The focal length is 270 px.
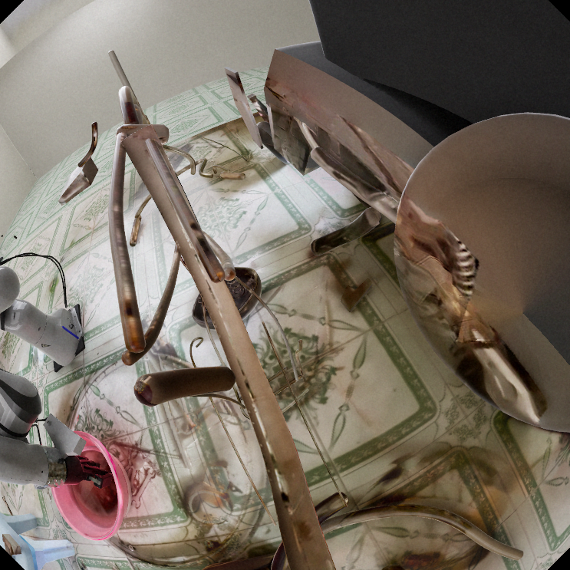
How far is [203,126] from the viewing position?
4.635 feet

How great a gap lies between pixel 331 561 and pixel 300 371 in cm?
37.2

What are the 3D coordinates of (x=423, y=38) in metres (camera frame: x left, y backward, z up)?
(-0.188, -0.216, 0.336)

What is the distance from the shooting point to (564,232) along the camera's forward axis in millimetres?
159

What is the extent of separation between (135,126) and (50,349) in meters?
0.701

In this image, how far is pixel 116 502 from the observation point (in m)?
0.389

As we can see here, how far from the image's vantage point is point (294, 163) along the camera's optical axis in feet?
2.421

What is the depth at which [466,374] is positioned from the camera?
1.304ft

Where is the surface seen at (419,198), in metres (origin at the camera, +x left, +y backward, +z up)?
(-0.176, -0.307, 0.114)

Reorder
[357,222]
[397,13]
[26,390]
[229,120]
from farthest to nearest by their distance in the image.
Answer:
[229,120] → [357,222] → [26,390] → [397,13]

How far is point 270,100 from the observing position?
2.010 ft

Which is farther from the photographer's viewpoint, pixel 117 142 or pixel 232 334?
pixel 232 334

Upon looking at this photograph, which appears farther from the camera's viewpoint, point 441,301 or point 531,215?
point 441,301

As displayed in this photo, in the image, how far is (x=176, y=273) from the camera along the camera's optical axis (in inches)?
15.31

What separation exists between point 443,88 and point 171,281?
482 mm

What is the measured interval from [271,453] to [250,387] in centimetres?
12.2

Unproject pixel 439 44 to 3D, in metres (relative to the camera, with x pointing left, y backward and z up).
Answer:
(-0.202, -0.202, 0.314)

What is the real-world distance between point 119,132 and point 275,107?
17.71 inches

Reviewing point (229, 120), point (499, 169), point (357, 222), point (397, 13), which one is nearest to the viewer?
point (499, 169)

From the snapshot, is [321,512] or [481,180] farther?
[321,512]

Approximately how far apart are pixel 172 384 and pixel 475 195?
1.208 ft

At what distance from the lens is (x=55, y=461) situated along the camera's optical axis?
0.289m

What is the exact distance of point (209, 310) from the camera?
0.473 meters
